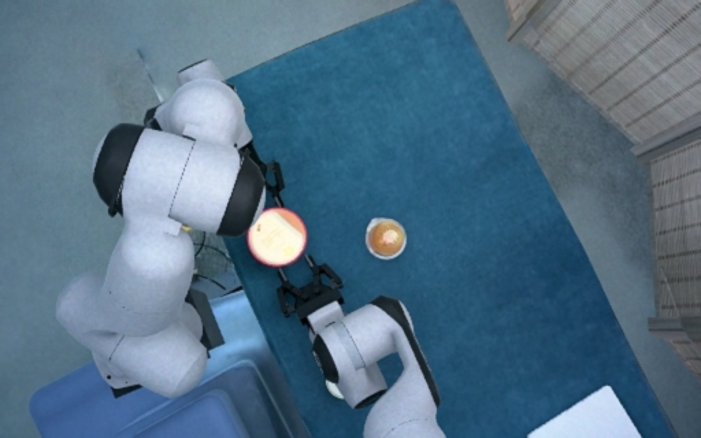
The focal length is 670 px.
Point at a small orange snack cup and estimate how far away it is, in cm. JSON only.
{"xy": [386, 241], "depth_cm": 142.4}
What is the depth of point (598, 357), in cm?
148.8
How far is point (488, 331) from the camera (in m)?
1.472
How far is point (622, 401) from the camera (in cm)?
147.9
